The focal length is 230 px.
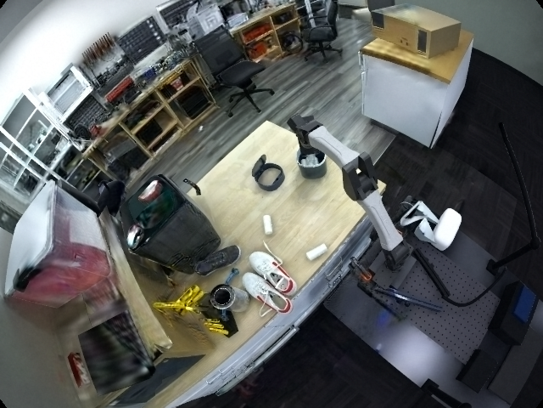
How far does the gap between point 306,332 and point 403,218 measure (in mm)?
1139

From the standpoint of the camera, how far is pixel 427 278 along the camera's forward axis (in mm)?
709

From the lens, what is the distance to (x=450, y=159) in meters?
1.747

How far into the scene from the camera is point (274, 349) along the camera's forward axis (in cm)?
126.0

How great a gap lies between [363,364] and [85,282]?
169.5 cm

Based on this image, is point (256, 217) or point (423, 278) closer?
point (423, 278)

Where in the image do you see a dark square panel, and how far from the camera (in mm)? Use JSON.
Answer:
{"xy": [110, 365], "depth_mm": 520}

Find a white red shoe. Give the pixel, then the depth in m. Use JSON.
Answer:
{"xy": [268, 291], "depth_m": 0.810}

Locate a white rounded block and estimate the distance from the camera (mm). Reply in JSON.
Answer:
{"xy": [452, 220], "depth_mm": 705}

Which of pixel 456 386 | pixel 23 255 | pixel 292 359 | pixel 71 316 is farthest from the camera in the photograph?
pixel 292 359

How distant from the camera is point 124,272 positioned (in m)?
0.692

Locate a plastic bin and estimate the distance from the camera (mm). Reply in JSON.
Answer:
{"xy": [65, 263], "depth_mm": 555}

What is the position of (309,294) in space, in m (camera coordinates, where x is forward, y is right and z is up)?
(1.042, 0.182, -0.436)

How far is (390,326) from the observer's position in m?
0.681

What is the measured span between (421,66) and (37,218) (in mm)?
2470

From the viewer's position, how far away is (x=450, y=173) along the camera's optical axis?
1688 millimetres

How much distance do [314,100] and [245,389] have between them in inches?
121.10

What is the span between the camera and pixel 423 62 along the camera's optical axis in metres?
1.307

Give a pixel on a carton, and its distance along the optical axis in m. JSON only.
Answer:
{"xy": [415, 29], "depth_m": 1.212}

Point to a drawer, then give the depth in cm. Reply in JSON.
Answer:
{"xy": [338, 254], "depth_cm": 95.9}

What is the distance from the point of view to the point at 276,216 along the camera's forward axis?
3.338 feet

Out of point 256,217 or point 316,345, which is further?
point 316,345

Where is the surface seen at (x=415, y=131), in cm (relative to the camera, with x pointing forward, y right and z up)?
(180.7, 135.8, 68.5)
